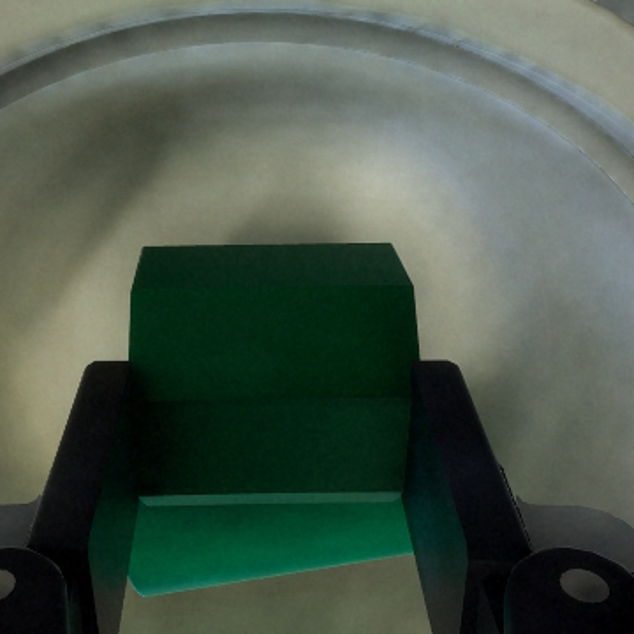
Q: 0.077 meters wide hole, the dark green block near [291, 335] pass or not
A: yes
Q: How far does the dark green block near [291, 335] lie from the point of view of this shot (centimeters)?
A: approximately 11.0 centimeters
